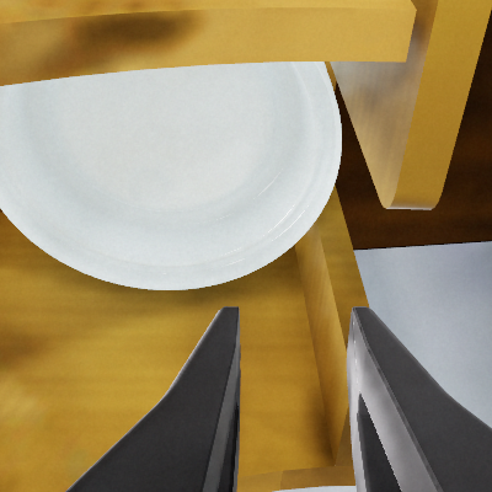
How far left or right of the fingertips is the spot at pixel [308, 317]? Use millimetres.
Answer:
8 millimetres right.
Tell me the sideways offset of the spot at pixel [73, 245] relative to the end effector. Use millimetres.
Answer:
59 millimetres left.
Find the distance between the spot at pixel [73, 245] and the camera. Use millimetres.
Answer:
Roughly 200 millimetres.
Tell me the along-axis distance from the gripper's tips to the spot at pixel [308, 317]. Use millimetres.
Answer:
Roughly 64 millimetres.
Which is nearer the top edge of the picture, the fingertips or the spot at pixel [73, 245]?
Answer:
The spot at pixel [73, 245].
